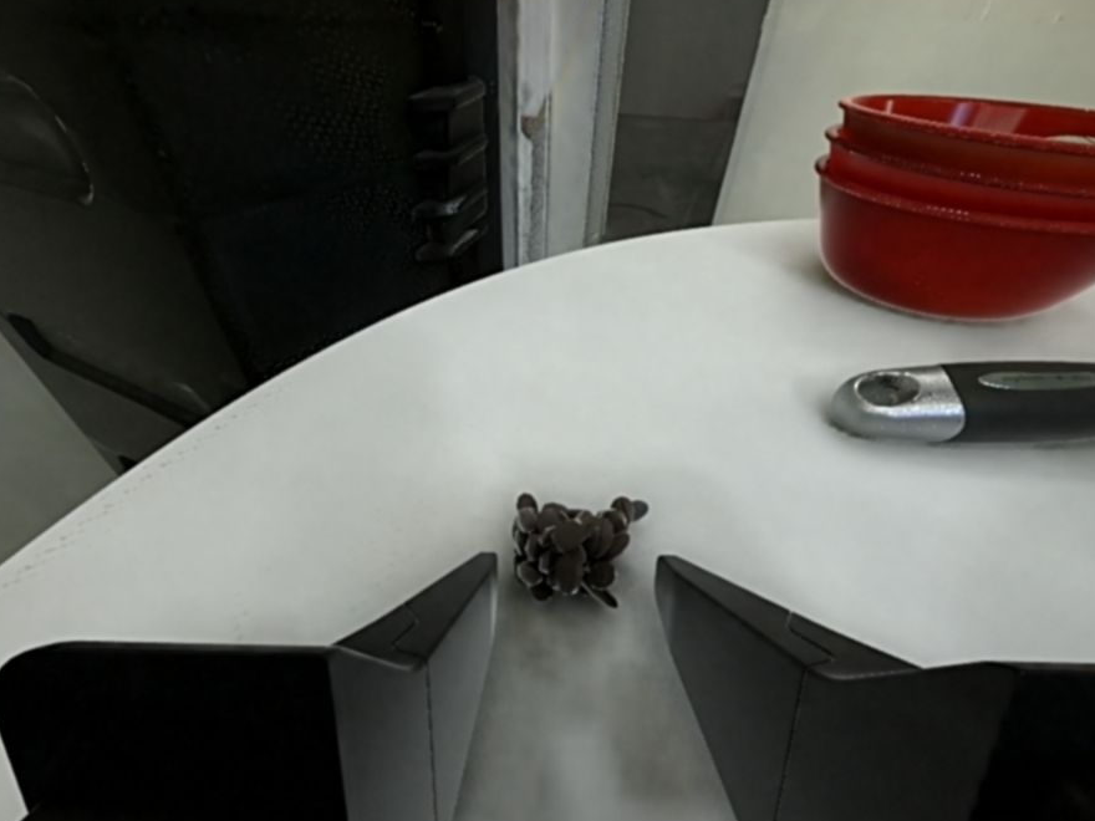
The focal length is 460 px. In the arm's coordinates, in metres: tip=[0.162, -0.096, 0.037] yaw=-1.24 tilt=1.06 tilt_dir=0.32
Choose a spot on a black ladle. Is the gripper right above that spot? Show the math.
Black ladle: at (968, 418)
Where the gripper would land: (574, 583)
Gap right in the image: about 0.139 m
Gap up in the image: about 0.067 m
Image right, in the arm's axes = (cos(yaw), sin(yaw)) = (cos(-1.24), sin(-1.24)) = (0.325, -0.946)
Image up, in the arm's axes = (-sin(yaw), cos(yaw)) = (0.946, 0.325)
Move = gap right * image right + gap up * image up = 0.139 * (0.325, -0.946) + 0.067 * (0.946, 0.325) = (0.109, -0.110) m
New position = tip + move = (0.162, -0.096) + (0.109, -0.110) = (0.271, -0.206) m
Distance to move = sqrt(0.109^2 + (-0.110)^2) = 0.155 m
Lined up (within 0.02 m)? 0.155 >= 0.02, so no
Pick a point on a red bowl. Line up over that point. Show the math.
Red bowl: at (913, 235)
Where the gripper would land: (574, 583)
Gap right in the image: about 0.165 m
Gap up in the image: about 0.171 m
Image right, in the arm's axes = (cos(yaw), sin(yaw)) = (cos(-1.24), sin(-1.24)) = (0.325, -0.946)
Image up, in the arm's axes = (-sin(yaw), cos(yaw)) = (0.946, 0.325)
Move = gap right * image right + gap up * image up = 0.165 * (0.325, -0.946) + 0.171 * (0.946, 0.325) = (0.215, -0.101) m
New position = tip + move = (0.162, -0.096) + (0.215, -0.101) = (0.377, -0.197) m
Distance to move = sqrt(0.215^2 + (-0.101)^2) = 0.238 m
Lined up to begin with (within 0.02 m)? 0.238 >= 0.02, so no
